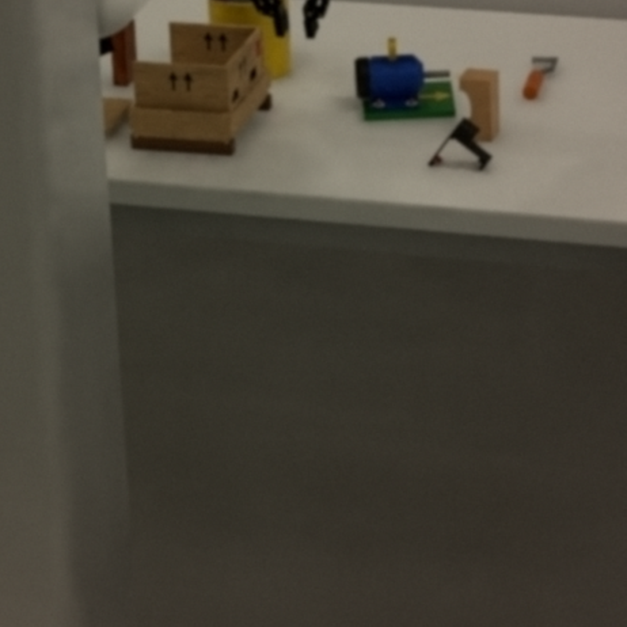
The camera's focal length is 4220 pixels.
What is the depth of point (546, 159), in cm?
373.9
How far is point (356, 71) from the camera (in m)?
3.856
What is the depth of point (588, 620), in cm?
433.6
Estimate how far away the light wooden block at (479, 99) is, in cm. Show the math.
Real size ≈ 6.4 cm
Opposite edges: (479, 69), (479, 140)
Size in pixels = 140 − 69 = 71 px
Depth = focal length × real size / size in pixels = 4220 × 6.4 / 71 = 380.4 cm
